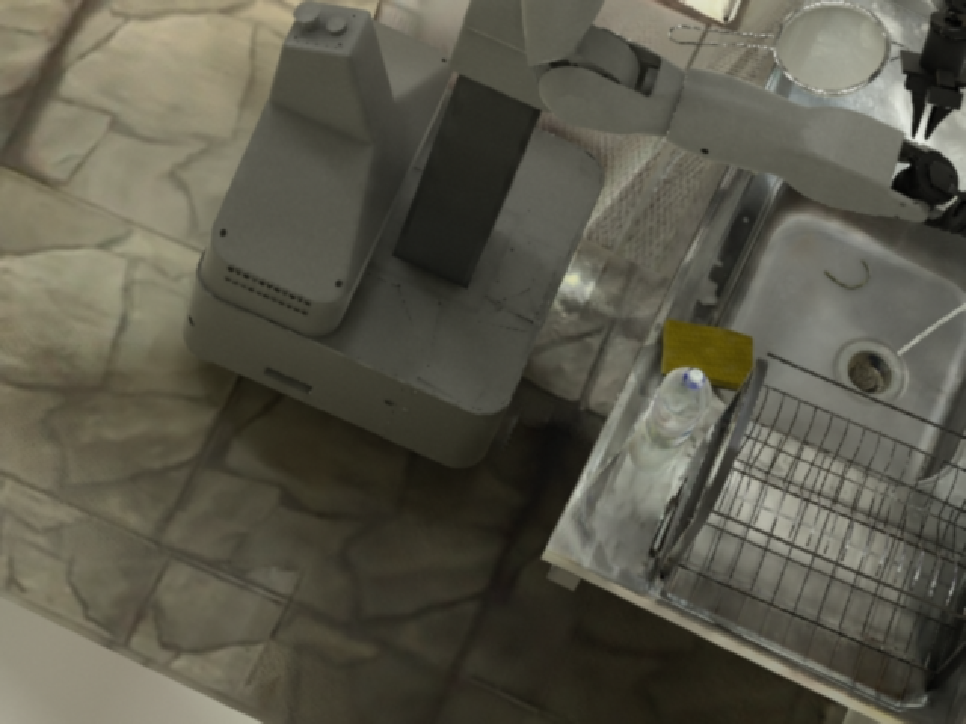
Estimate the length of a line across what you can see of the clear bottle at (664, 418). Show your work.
Real size ≈ 5.8 cm
Endpoints: (649, 410), (690, 433)
Apparent size = √((690 − 649)² + (433 − 410)²) = 47 px
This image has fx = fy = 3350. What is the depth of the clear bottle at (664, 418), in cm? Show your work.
Distance from the camera = focal length × real size ÷ apparent size = 3350 × 5.8 ÷ 47 = 413.4 cm
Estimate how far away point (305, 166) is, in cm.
478.4
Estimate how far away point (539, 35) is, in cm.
399.5
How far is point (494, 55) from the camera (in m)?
4.418
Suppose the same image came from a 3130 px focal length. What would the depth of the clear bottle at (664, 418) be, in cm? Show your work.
Distance from the camera = focal length × real size ÷ apparent size = 3130 × 5.8 ÷ 47 = 386.3 cm
